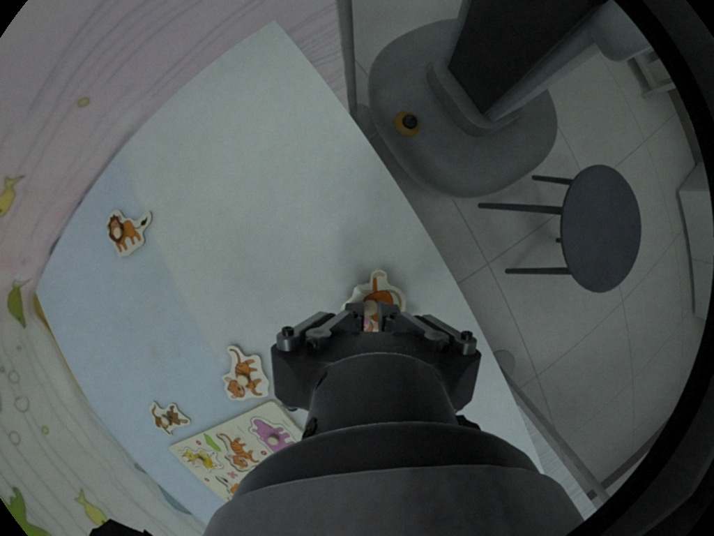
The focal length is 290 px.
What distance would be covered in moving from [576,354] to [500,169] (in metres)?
1.00

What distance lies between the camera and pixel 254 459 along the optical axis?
0.30m

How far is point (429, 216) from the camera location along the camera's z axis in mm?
978

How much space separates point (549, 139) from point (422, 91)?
16.10 inches

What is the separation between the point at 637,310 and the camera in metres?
1.02

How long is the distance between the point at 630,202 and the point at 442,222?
62.7 cm

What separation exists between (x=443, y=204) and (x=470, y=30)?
63.6 centimetres

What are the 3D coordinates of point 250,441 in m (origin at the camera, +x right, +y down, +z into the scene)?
(-0.127, 0.207, 0.291)

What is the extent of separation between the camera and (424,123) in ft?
2.23

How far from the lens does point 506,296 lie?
1020 mm

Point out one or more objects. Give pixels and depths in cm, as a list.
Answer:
- wooden puzzle board (236,460): 30.2 cm

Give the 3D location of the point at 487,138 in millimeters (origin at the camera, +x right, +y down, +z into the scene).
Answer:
(349, -345, 675)

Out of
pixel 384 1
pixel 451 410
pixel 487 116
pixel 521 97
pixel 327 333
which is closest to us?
pixel 451 410

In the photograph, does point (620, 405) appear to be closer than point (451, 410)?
No

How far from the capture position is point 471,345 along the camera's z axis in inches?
4.50

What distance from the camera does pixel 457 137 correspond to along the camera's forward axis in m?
0.68

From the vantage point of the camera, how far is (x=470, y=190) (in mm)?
733

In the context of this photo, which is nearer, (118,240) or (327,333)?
(327,333)
